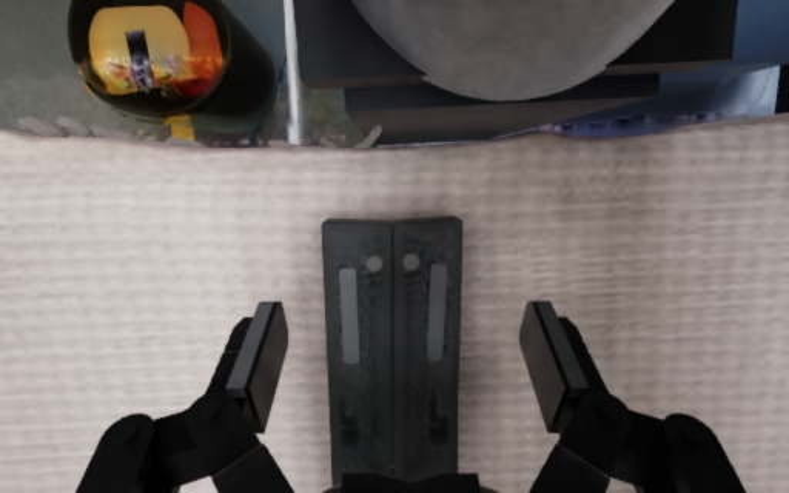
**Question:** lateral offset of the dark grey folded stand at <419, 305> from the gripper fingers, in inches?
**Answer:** right: 0.3

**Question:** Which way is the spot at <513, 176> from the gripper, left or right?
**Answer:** right

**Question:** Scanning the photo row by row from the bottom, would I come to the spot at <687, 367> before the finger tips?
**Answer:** yes

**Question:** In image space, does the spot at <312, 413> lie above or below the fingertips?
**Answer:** below

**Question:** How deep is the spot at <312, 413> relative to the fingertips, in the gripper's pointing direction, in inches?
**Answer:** 0.4

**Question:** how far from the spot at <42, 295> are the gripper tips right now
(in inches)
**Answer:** 6.9

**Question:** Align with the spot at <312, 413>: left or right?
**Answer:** left

